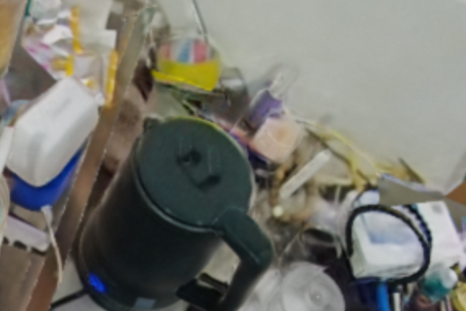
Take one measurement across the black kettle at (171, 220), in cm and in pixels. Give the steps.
True span ≈ 19.9 cm
Edge pixels: (108, 187), (267, 270)
Span in pixels = √((267 - 108)² + (270 - 187)²) = 179 px
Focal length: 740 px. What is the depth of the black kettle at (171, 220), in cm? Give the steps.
Depth = focal length · true span / span in pixels = 740 · 19.9 / 179 = 82.3 cm
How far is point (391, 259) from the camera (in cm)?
100.3
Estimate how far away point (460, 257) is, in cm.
103.8
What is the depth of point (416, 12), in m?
0.95
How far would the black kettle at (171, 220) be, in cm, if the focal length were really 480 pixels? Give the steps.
Depth = focal length · true span / span in pixels = 480 · 19.9 / 179 = 53.4 cm
